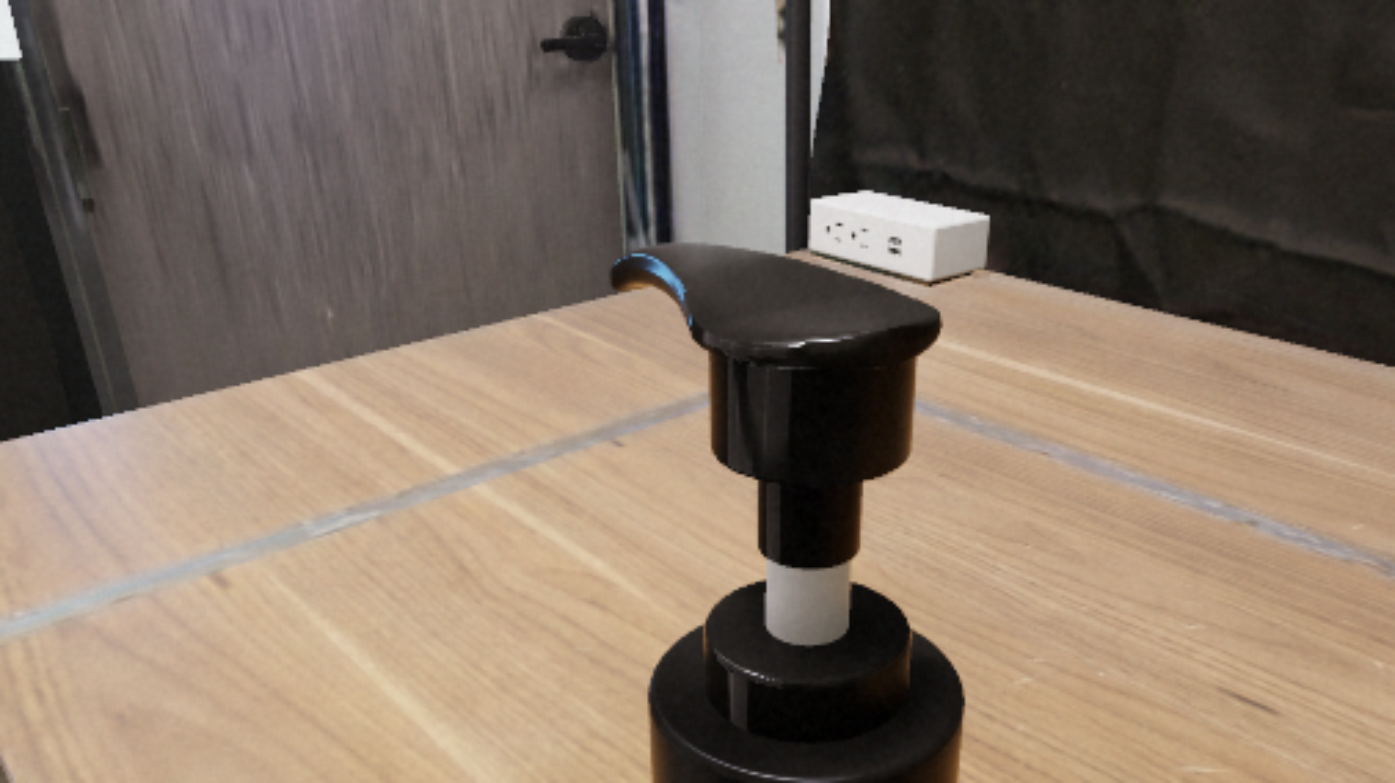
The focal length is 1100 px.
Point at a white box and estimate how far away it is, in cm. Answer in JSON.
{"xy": [933, 232], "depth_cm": 85.9}
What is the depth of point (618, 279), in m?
0.114
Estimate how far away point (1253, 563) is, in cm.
48.7
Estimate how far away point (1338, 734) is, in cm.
38.1
